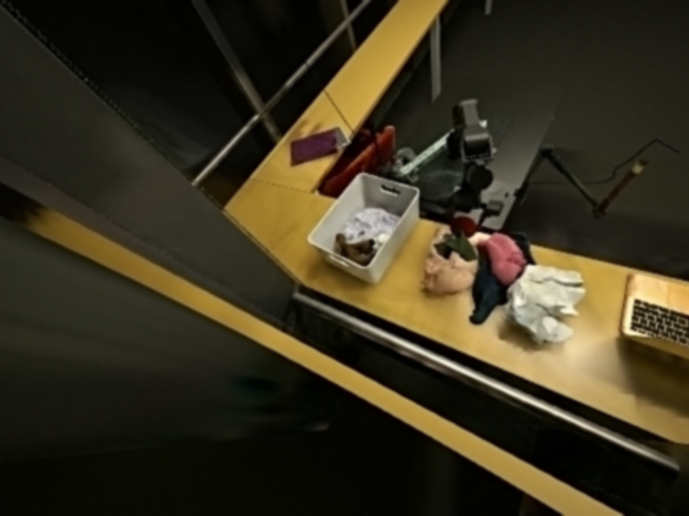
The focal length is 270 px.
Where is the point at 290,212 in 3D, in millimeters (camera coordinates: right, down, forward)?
(-255, -230, 1381)

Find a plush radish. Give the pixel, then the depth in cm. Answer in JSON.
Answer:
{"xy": [462, 227], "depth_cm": 78.4}

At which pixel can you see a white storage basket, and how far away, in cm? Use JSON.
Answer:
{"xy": [320, 237], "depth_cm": 109.1}

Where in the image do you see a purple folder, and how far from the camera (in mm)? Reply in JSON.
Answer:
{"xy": [299, 146], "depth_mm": 1643}

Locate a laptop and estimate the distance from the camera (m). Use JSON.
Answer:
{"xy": [666, 323], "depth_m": 0.667}

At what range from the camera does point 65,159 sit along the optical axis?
40.0 cm

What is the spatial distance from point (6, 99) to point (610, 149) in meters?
2.833

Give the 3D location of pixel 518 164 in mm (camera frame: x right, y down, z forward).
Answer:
(757, -405, 1084)

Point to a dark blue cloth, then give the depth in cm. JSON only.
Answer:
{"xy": [491, 287], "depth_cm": 82.6}

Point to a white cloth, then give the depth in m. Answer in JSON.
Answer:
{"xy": [536, 320], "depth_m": 0.715}

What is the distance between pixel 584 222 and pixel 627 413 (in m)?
1.440

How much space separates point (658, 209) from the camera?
149.3 cm

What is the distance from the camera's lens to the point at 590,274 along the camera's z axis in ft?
2.620

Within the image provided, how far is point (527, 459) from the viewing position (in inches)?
45.13

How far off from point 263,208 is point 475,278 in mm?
1096

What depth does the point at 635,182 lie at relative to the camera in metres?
1.621

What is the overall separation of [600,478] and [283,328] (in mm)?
970

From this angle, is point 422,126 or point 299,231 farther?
point 422,126

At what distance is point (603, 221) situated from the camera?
1567 millimetres

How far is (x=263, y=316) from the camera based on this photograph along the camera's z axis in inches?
32.06

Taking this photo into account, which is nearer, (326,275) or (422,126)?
(326,275)

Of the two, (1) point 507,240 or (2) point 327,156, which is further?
(2) point 327,156

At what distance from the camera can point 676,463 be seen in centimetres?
44.2
